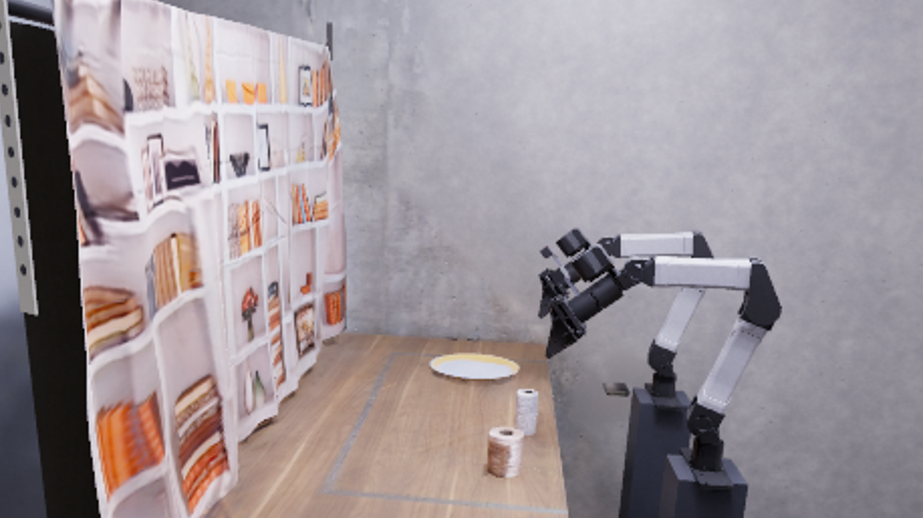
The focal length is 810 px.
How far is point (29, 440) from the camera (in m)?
2.366
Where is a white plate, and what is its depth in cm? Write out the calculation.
Location: (506, 367)
Edge pixels: (431, 367), (519, 367)
Apparent size = 519 − 431 = 88 px
True size ≈ 26.1 cm
Depth = focal length × true size / apparent size = 810 × 26.1 / 88 = 240.2 cm
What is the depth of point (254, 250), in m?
1.754
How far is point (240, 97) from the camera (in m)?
1.631
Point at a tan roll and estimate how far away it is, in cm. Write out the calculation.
Location: (508, 446)
Edge pixels: (505, 427), (505, 477)
Apparent size = 477 − 427 = 50 px
True size ≈ 10.4 cm
Depth = focal length × true size / apparent size = 810 × 10.4 / 50 = 168.5 cm
